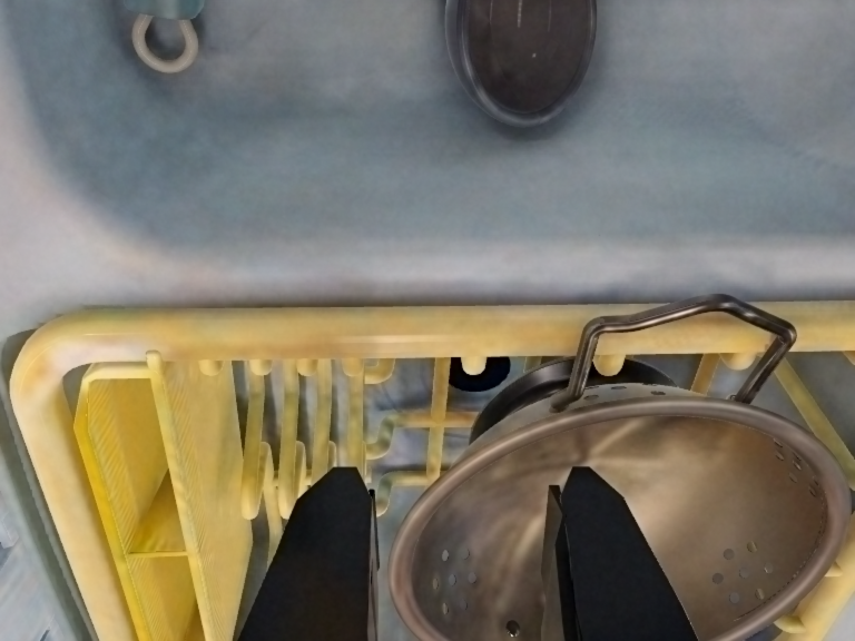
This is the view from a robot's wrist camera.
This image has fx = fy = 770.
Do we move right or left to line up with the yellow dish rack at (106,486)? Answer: Left.
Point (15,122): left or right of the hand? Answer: Left.
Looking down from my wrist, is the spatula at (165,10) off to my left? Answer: Yes.
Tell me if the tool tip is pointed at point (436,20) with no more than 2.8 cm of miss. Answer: No.
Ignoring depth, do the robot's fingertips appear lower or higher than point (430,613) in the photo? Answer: Higher.
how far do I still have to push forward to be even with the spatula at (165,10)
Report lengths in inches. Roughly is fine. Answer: 3 in.
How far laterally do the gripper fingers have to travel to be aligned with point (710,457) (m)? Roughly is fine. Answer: Right: 0.06 m.
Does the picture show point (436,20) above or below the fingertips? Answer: Above.
